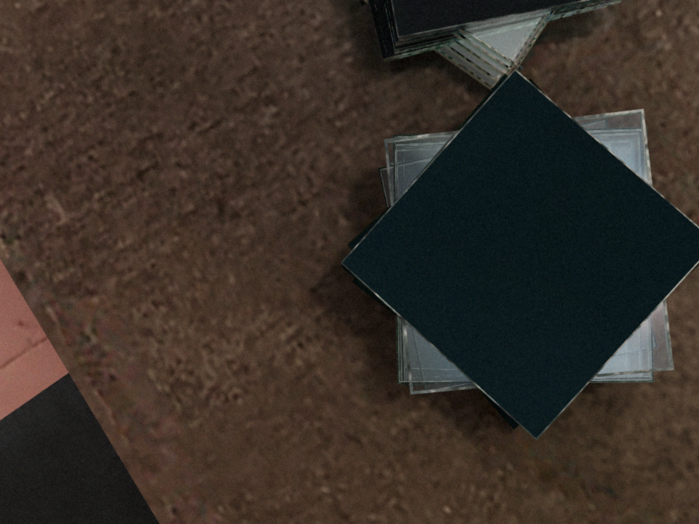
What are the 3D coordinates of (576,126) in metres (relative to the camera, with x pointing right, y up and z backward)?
(0.074, 0.044, -0.348)

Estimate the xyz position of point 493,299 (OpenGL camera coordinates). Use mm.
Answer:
(47, -12, -348)

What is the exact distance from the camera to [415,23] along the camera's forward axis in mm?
380

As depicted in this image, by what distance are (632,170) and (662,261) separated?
0.102 feet

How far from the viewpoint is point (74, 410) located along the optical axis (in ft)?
2.52

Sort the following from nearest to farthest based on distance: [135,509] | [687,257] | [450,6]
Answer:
[687,257]
[450,6]
[135,509]

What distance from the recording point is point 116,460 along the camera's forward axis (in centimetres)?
76.3

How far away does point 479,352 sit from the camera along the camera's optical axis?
0.35 metres

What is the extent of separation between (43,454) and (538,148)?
0.54 metres

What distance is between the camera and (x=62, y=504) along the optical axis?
30.14 inches

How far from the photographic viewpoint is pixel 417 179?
35.2 cm

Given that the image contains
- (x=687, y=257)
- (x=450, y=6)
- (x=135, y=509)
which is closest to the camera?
(x=687, y=257)

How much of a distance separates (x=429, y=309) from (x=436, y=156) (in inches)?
1.99

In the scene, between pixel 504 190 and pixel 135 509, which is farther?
pixel 135 509

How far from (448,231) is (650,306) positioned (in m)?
0.07

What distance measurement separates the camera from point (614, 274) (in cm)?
34.5

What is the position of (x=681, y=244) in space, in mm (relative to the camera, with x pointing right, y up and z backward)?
(107, 6, -343)

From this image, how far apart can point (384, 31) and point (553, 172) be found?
0.334ft

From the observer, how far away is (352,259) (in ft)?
1.16

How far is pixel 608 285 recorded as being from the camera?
13.57 inches

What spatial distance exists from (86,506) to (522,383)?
1.651 feet

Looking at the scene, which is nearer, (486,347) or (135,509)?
(486,347)
